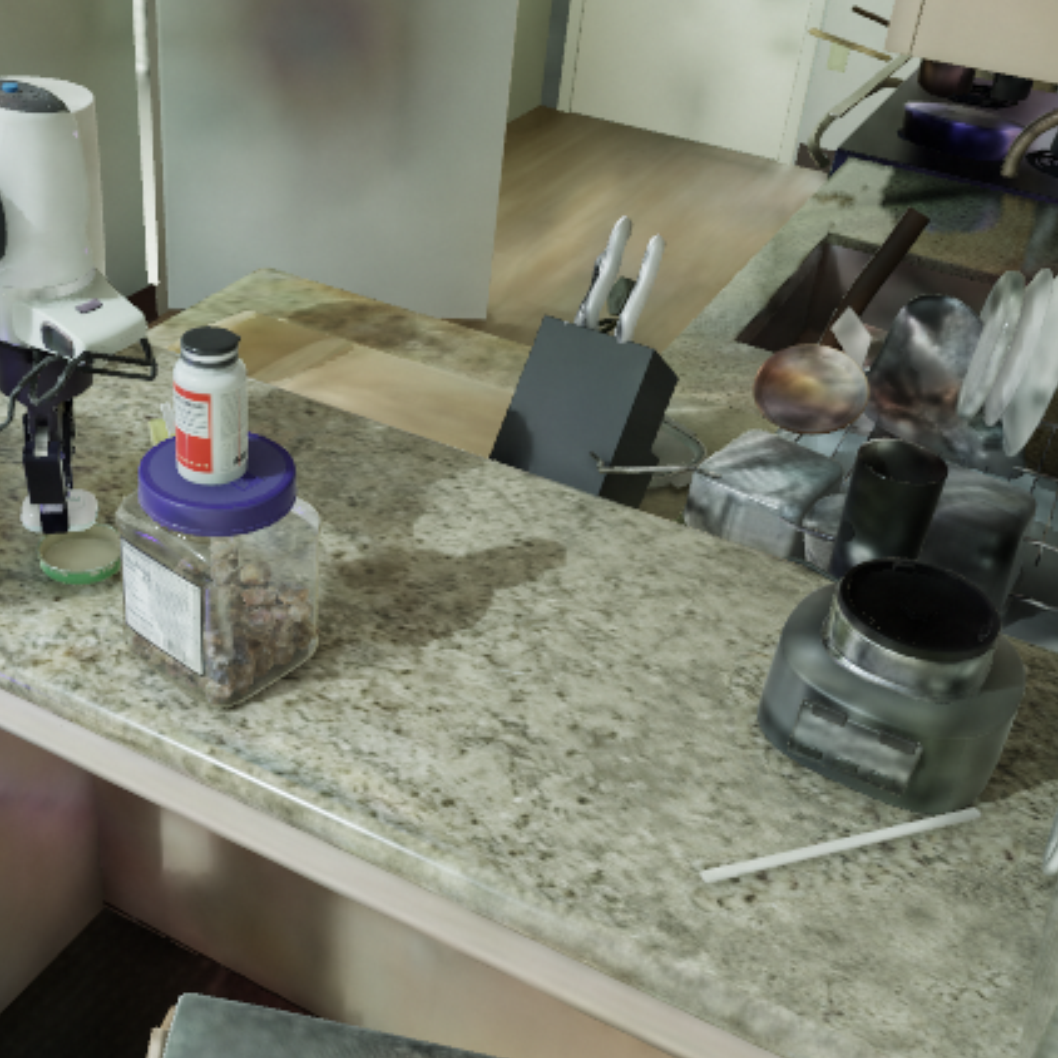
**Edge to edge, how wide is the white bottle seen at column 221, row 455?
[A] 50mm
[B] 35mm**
[A] 50mm

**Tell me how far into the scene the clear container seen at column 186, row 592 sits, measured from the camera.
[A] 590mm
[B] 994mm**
[B] 994mm

